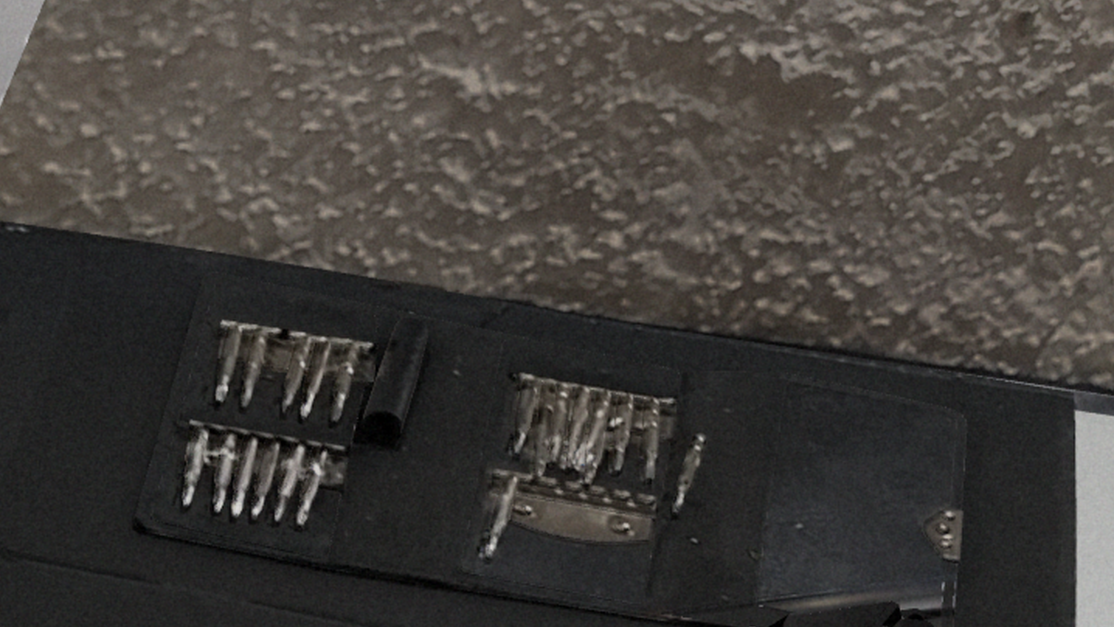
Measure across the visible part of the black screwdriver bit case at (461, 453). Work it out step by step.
Physical size ≈ 20.3 cm
Edge pixels: (167, 402), (961, 542)
Apparent size = √((961 - 167)² + (542 - 402)²) = 806 px
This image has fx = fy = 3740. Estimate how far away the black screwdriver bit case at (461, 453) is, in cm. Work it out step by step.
Depth = focal length · physical size / apparent size = 3740 · 20.3 / 806 = 94.2 cm
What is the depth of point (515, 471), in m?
0.94
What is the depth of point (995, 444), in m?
0.97
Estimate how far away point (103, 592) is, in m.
0.90
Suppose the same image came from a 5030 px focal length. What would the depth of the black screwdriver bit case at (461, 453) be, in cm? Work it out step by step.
Depth = focal length · physical size / apparent size = 5030 · 20.3 / 806 = 126.7 cm
